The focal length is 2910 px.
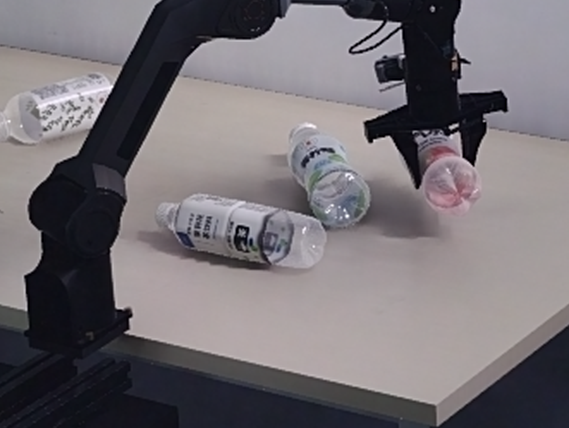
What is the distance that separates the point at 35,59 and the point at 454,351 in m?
1.15

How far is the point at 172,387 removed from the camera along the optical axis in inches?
162.47

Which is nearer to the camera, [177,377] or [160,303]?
[160,303]

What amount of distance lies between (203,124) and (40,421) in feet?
2.69

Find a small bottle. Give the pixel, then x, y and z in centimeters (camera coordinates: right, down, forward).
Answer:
[54,102], at (-29.3, -14.2, 368.9)

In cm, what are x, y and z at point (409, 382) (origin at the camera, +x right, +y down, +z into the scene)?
(12.8, 17.2, 299.1)

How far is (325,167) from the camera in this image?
11.102 ft

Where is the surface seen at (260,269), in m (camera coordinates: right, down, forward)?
(-0.027, 0.062, 3.288)

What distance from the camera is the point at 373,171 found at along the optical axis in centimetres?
354.5

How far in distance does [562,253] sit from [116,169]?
54.7 centimetres

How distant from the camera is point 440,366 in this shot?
3.02 metres

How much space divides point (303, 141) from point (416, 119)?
23.2 centimetres

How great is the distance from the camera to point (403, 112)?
330.7 cm

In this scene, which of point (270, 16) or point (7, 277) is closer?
point (270, 16)

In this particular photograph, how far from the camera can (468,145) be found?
3311 millimetres

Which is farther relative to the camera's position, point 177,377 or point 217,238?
point 177,377

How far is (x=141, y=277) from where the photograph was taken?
3.29 metres

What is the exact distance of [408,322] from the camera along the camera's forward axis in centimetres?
312.9
